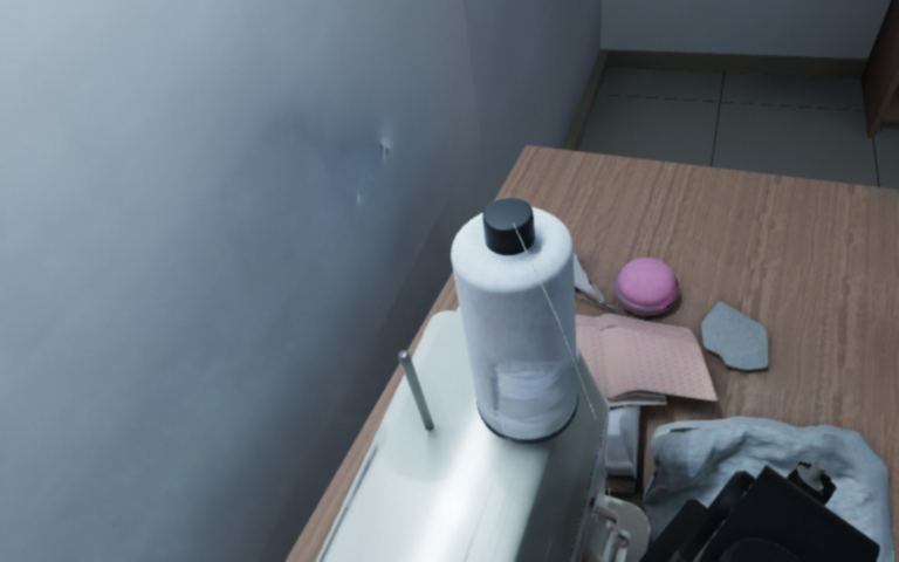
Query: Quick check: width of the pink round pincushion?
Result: The span of the pink round pincushion from edge to edge is 0.068 metres.
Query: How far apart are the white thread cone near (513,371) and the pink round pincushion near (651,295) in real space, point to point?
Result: The real-world distance between the white thread cone near (513,371) and the pink round pincushion near (651,295) is approximately 0.422 metres.
